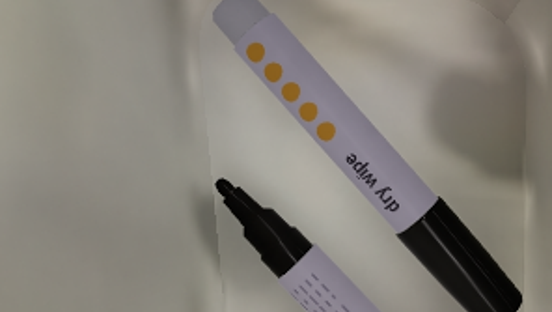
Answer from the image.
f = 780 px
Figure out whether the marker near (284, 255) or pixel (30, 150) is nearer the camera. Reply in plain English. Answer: I'd say pixel (30, 150).
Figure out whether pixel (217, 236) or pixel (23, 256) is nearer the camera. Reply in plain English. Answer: I'd say pixel (23, 256).
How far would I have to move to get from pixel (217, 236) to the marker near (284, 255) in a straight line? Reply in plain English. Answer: Straight line: 2.5 cm.
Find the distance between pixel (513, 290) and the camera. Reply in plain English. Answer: 23.1 cm or so.
